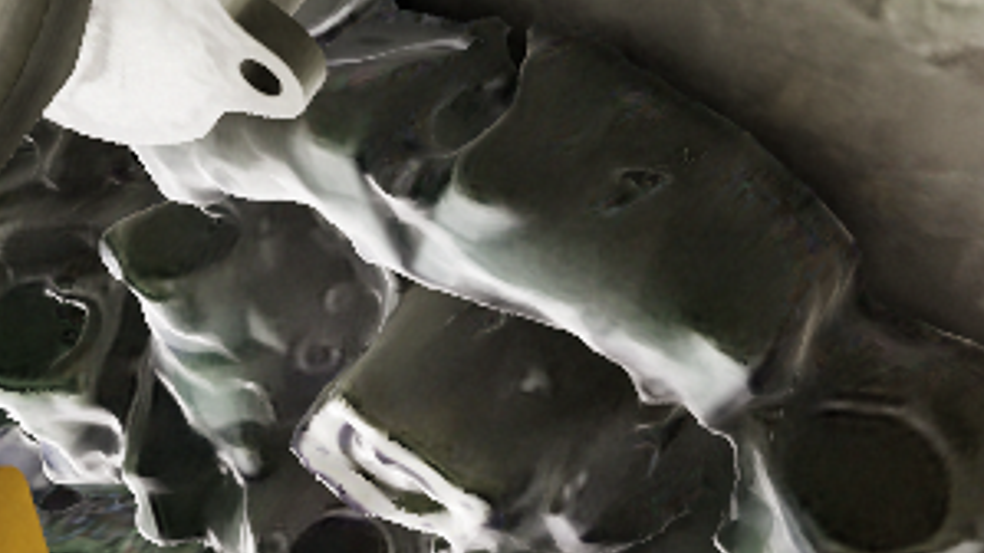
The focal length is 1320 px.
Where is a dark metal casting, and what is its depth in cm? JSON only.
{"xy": [758, 261], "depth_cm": 46.4}
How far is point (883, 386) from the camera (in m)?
0.493
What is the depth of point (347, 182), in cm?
46.0
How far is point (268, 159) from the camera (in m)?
0.474
